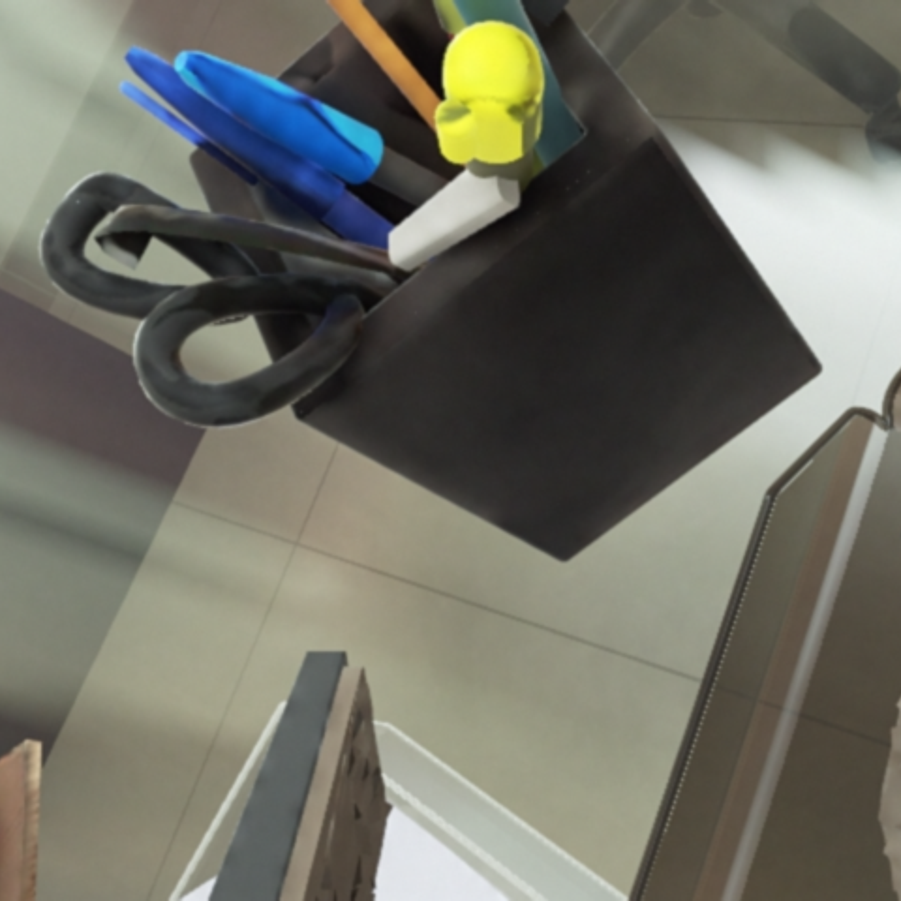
Prompt: From the wrist camera view, how far is the black scissors at x=211, y=233 from the fingertips?
Response: 11.2cm in a straight line.

Prompt: The distance from the gripper fingertips to the orange writing utensil at x=413, y=91 is what?
Response: It measures 15.0cm.

Prompt: sideways offset the spot at pixel x=395, y=184 vs gripper
Response: Approximately 4.8cm to the left.

Prompt: Work out how far left or right the spot at pixel x=320, y=59 is from the claw.
Response: Around 6.0cm to the left.

Prompt: lateral delta fingertips to the spot at pixel x=691, y=261
Response: Around 1.3cm to the right.

Prompt: Going 27cm along the direction the fingers point: short of the spot at pixel x=395, y=184 still? Answer yes or no.
Response: No

